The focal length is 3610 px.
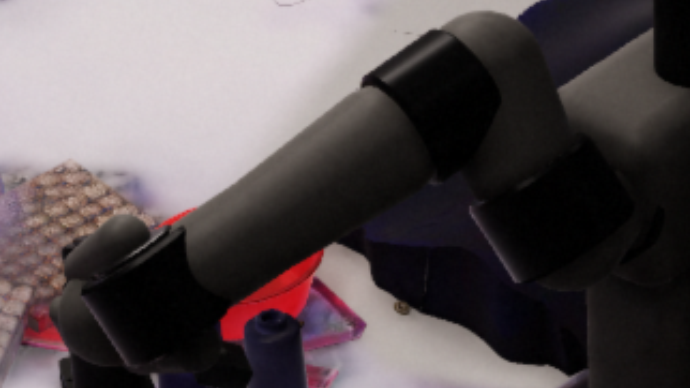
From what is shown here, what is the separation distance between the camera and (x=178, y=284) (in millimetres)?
2341

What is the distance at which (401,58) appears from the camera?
238.6cm

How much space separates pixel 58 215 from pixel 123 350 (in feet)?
2.74

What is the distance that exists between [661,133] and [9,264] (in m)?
0.86

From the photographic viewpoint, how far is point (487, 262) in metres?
2.95

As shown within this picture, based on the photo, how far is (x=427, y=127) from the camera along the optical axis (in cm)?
235.9

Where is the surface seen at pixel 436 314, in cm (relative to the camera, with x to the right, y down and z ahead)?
(7.7, 10.1, 304.2)

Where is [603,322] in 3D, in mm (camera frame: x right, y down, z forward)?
(182, 90, 2549)

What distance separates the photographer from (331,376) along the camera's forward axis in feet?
9.77

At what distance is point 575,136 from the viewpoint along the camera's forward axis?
242.8 cm

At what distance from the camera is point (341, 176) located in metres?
2.35

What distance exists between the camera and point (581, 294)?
9.674 feet

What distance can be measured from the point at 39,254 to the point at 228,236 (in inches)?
31.94

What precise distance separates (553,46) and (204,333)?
3.180ft

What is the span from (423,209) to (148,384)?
38.0cm

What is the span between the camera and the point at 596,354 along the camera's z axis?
2571 millimetres

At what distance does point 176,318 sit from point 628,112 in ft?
1.14

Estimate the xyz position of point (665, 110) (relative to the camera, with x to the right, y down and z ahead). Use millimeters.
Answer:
(217, -57, 2448)
